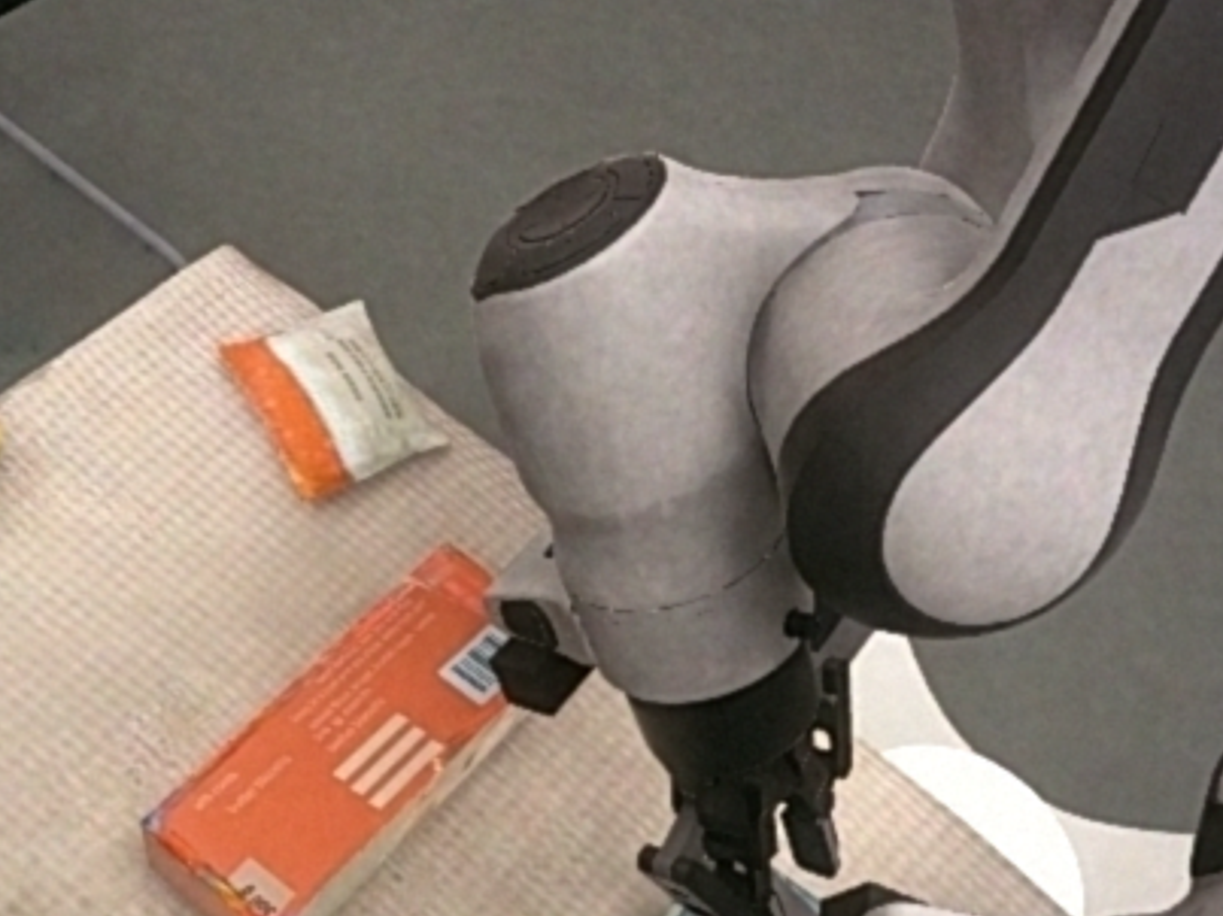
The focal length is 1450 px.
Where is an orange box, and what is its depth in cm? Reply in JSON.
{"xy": [326, 762], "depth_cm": 69.2}
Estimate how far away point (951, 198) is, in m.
0.46
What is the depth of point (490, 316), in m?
0.45
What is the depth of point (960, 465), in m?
0.38
